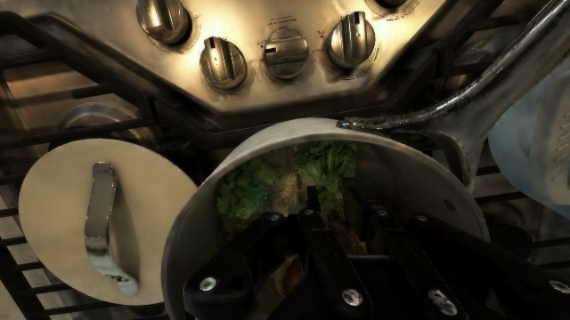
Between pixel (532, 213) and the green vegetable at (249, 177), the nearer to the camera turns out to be the green vegetable at (249, 177).
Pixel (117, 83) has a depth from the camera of 21 cm.
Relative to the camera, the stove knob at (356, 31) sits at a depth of 19 cm.
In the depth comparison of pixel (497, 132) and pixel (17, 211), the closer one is pixel (497, 132).
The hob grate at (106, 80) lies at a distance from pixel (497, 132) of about 35 cm.
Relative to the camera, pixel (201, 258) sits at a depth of 19 cm.
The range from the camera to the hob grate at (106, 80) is 21 cm.
